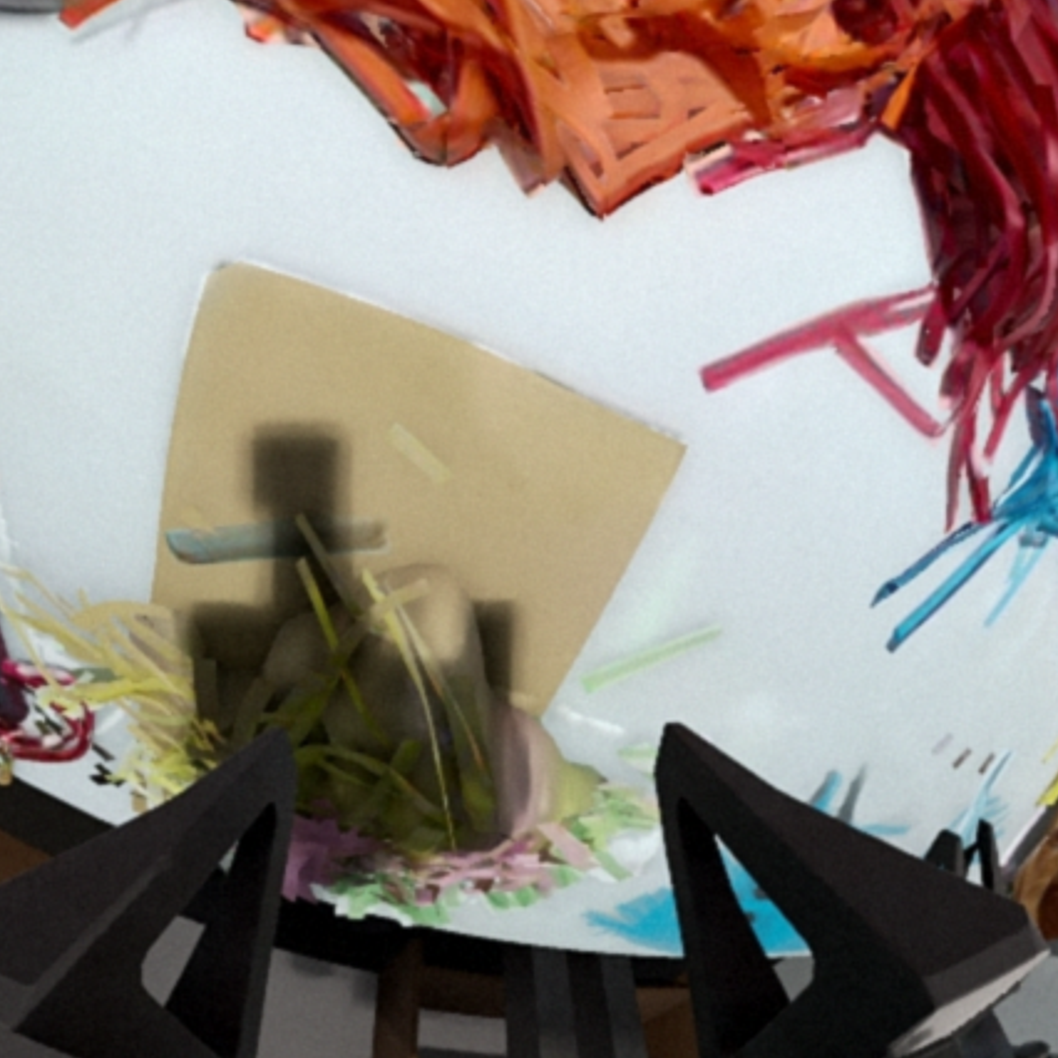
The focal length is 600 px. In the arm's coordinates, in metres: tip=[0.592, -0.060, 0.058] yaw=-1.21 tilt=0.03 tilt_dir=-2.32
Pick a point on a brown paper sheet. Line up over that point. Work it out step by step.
Brown paper sheet: at (346, 368)
Spot straight below the gripper: (467, 516)
Offset right in the picture ≈ -0.039 m
Offset up in the picture ≈ 0.053 m
Picture right, in the arm's axes = (cos(yaw), sin(yaw)) = (cos(-1.21), sin(-1.21)) = (0.353, -0.936)
Picture up, in the arm's axes = (-sin(yaw), cos(yaw)) = (0.936, 0.353)
Move = offset right · picture right + offset up · picture up = -0.039 · (0.353, -0.936) + 0.053 · (0.936, 0.353) = (0.036, 0.055) m
Target = tip + move = (0.592, -0.060) + (0.036, 0.055) = (0.628, -0.005) m
Length of the move = √(0.036² + 0.055²) = 0.066 m
Lined up to begin with (within 0.02 m)? 0.066 ≥ 0.02, so no
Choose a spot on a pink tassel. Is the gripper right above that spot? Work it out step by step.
Pink tassel: at (316, 850)
Spot straight below the gripper: (467, 516)
Offset right in the picture ≈ -0.058 m
Offset up in the picture ≈ -0.102 m
Picture right, in the arm's axes = (cos(yaw), sin(yaw)) = (cos(-1.21), sin(-1.21)) = (0.353, -0.936)
Picture up, in the arm's axes = (-sin(yaw), cos(yaw)) = (0.936, 0.353)
Move = offset right · picture right + offset up · picture up = -0.058 · (0.353, -0.936) + (-0.102) · (0.936, 0.353) = (-0.116, 0.018) m
Target = tip + move = (0.592, -0.060) + (-0.116, 0.018) = (0.476, -0.042) m
Length of the move = √((-0.116)² + 0.018²) = 0.117 m
Lined up (within 0.02 m)? 0.117 ≥ 0.02, so no
